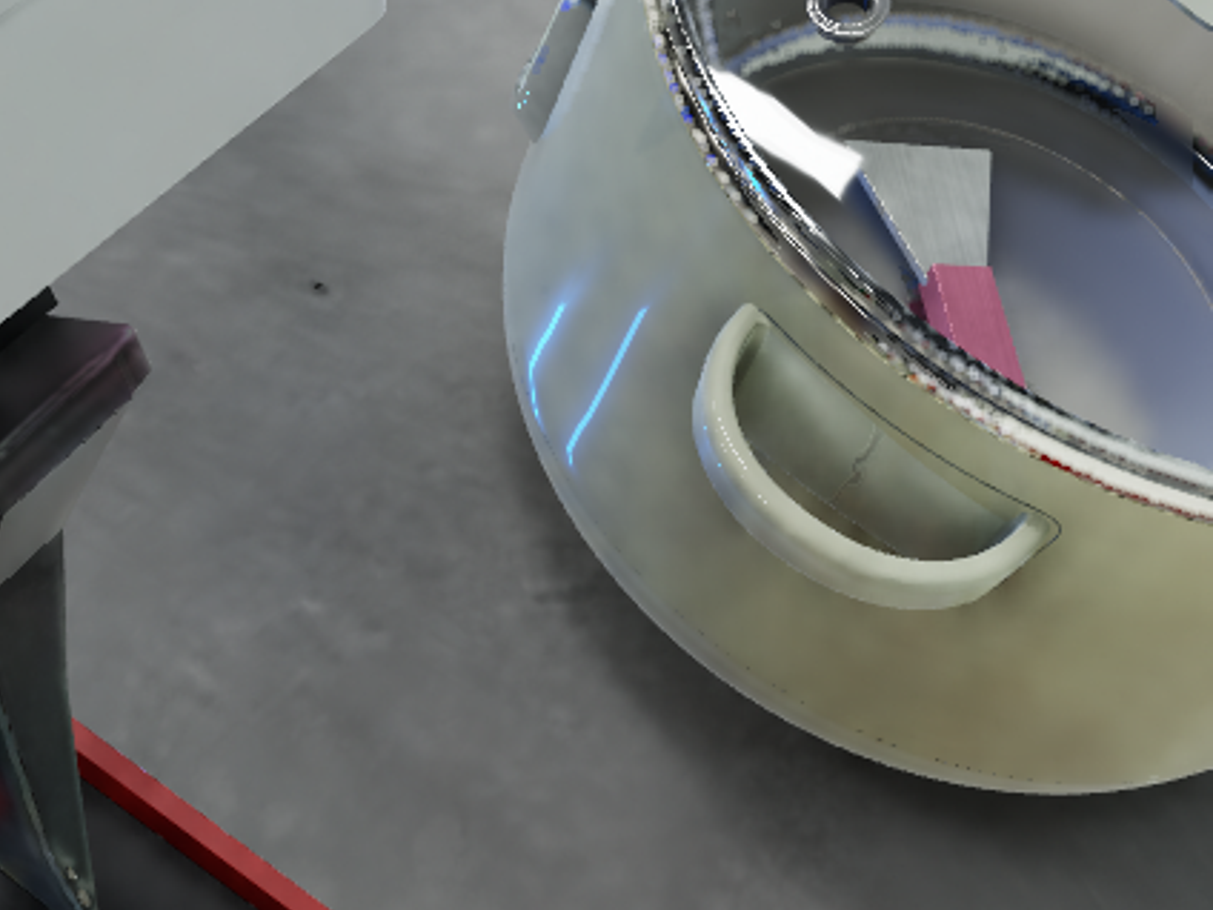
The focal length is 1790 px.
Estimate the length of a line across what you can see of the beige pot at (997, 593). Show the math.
Real size ≈ 20.1 cm
Edges: (521, 174), (1170, 780)
Size in the image = sqrt((1170 - 521)^2 + (780 - 174)^2) = 888 px
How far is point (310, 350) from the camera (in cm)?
46.1
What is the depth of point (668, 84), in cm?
34.3
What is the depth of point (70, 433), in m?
0.191
